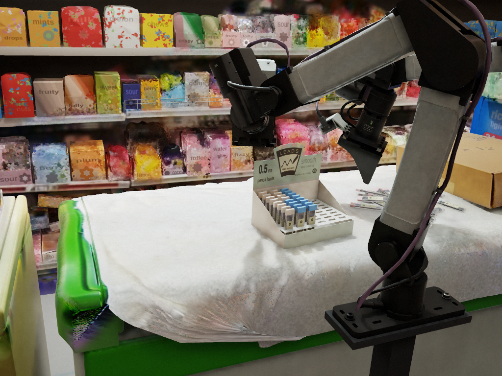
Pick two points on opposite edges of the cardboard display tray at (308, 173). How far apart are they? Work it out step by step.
True size: about 21.1 cm
Edge pixels: (284, 144), (307, 244)
Size in the image = sqrt((307 - 284)^2 + (244 - 144)^2) = 103 px
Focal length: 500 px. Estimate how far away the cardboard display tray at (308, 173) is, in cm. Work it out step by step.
Depth = focal length * true size / size in the image = 500 * 21.1 / 103 = 102.4 cm
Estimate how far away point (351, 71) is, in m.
0.671
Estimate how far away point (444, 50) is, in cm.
57.8
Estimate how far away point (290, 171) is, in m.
1.040
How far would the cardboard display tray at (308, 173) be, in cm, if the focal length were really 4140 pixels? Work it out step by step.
Depth = focal length * true size / size in the image = 4140 * 21.1 / 103 = 848.1 cm
